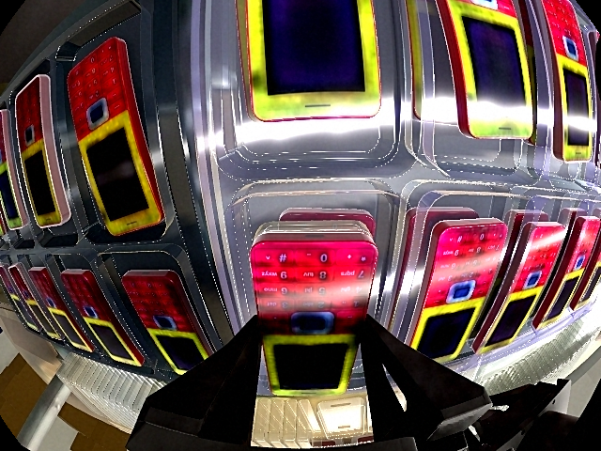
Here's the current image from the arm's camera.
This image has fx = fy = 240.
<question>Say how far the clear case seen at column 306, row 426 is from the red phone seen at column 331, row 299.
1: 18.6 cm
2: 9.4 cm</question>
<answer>1</answer>
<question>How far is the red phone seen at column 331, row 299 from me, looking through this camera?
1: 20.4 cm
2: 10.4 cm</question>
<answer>2</answer>
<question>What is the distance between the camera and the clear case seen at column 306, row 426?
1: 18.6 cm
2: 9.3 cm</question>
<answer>1</answer>
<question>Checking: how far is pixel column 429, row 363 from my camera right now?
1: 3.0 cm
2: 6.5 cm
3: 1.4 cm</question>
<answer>2</answer>
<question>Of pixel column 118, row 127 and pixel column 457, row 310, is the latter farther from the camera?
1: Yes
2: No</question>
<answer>1</answer>
